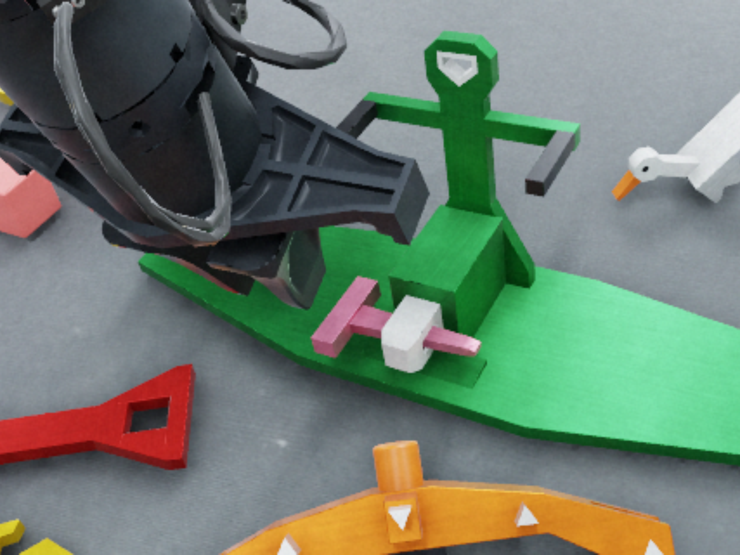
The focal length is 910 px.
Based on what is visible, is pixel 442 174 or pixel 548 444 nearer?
pixel 548 444

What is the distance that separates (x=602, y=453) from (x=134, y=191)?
27.9 centimetres

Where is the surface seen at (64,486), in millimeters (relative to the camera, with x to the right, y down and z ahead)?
(-145, 99, 428)

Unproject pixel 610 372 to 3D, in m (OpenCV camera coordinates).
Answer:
(0.111, 0.043, 0.417)

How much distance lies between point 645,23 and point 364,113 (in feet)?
1.12

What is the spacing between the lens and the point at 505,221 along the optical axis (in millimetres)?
449

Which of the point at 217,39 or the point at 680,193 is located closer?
the point at 217,39

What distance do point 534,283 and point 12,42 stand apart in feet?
1.01

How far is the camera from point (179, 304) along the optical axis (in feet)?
1.70

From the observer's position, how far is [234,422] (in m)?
0.44

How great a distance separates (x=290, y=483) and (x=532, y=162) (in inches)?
10.51

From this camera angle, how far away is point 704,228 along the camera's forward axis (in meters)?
0.50

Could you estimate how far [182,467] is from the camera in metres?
0.42

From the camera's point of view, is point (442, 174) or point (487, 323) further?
point (442, 174)

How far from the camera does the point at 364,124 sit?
1.408ft

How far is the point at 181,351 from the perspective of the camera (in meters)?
0.49

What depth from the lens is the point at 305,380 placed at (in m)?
0.46
